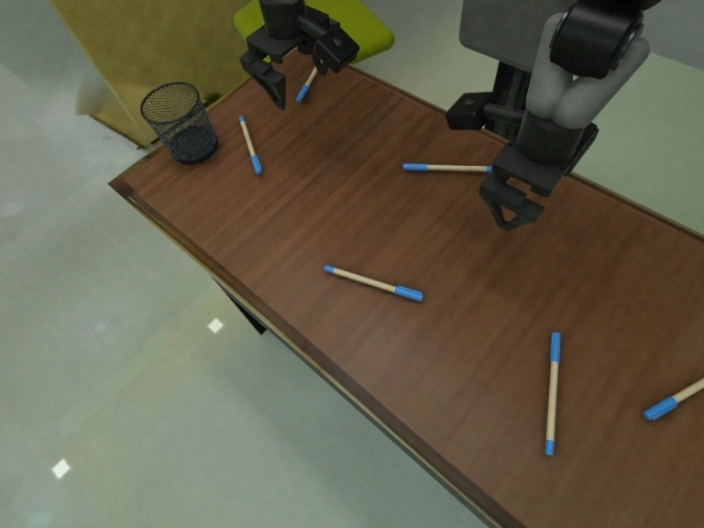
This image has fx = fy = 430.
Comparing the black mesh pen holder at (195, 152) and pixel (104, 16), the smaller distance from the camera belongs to the black mesh pen holder at (195, 152).
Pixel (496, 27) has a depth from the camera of 2 ft.
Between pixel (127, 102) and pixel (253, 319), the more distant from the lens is pixel (127, 102).
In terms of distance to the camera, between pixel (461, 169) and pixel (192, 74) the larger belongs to pixel (192, 74).
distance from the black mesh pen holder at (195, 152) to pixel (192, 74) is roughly 4 ft
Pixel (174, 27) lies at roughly 5 ft from the camera.
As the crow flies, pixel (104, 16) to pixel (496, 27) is 4 ft.
